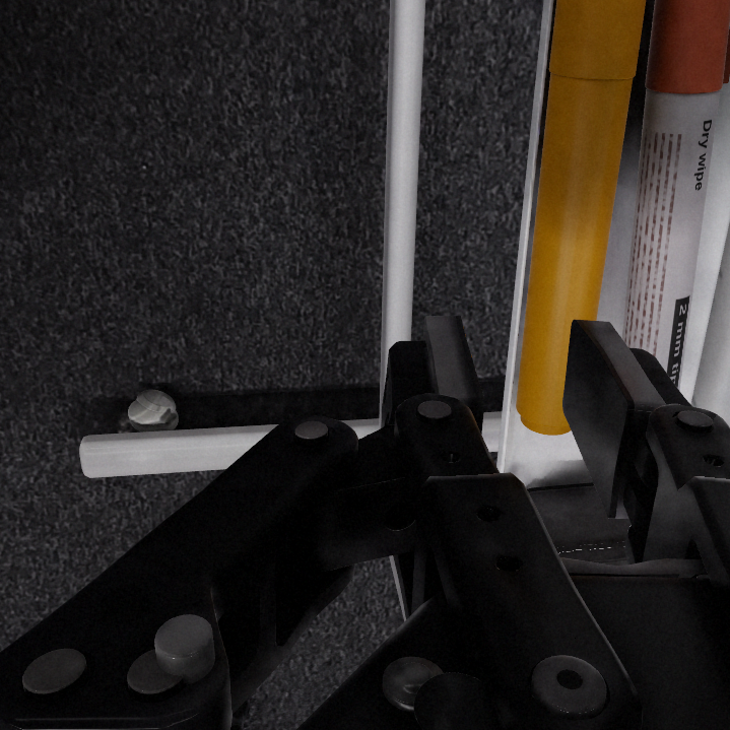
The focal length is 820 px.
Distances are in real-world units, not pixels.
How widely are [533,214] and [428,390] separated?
10.4 cm

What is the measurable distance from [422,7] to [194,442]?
0.570m

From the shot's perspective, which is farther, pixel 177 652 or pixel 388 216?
pixel 388 216

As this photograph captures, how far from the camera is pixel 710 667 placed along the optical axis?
0.082 m

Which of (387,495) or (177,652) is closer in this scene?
(177,652)

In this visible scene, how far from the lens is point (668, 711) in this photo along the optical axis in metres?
0.077

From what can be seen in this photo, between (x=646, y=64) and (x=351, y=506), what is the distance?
15.6 cm

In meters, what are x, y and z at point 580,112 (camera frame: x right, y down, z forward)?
(0.052, -0.062, 0.196)

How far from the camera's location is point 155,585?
0.090 meters

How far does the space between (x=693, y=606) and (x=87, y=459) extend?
0.997 metres

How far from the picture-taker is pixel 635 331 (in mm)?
233

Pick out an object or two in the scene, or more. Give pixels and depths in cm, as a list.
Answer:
- white marker (661,322): 22.8 cm
- yellow-orange marker (577,223): 20.9 cm

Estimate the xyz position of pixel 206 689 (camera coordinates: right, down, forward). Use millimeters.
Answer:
(-14, 30, 77)

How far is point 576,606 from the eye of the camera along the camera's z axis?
7.9 cm

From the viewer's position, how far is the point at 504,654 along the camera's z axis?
0.073 m

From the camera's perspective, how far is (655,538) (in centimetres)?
11.6

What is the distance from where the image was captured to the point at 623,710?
0.067 metres

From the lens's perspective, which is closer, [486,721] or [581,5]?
[486,721]
